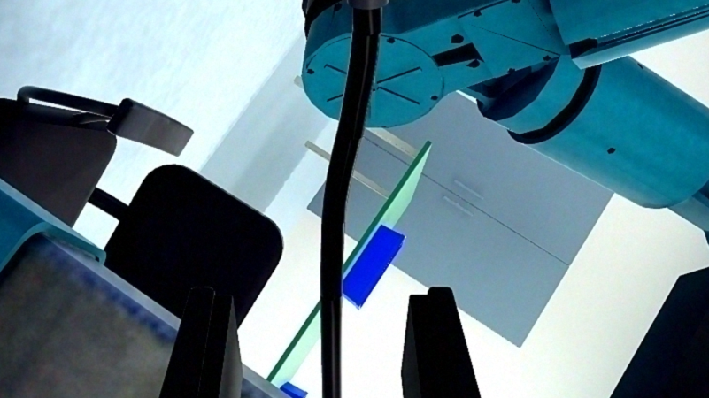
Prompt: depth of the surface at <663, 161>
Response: 46.4 centimetres.

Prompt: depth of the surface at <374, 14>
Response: 10.0 centimetres.

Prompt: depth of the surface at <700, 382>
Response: 44.1 centimetres.

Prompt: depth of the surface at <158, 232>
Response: 155.1 centimetres.

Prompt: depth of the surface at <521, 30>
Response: 32.3 centimetres.

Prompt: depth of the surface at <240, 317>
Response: 157.2 centimetres.

